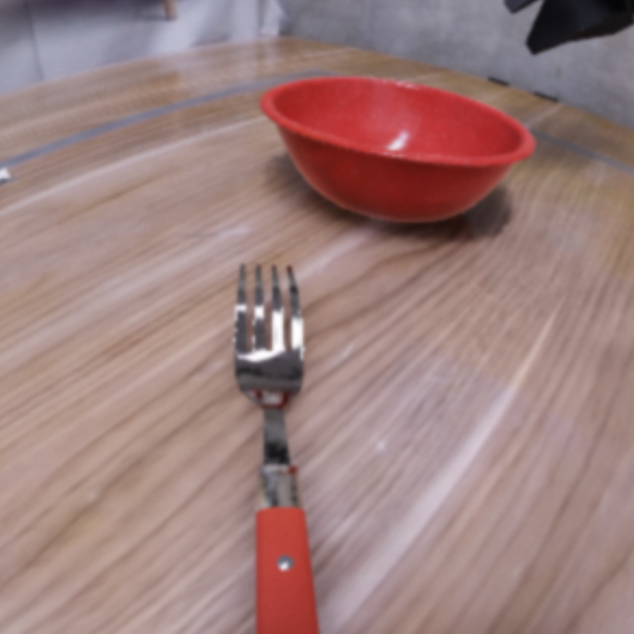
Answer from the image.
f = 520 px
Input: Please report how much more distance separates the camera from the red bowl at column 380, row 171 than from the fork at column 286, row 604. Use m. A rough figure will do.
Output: The gap is 0.12 meters.
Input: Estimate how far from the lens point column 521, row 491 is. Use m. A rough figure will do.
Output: Close to 0.16 meters.
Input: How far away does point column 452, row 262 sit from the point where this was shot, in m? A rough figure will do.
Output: 0.26 meters.
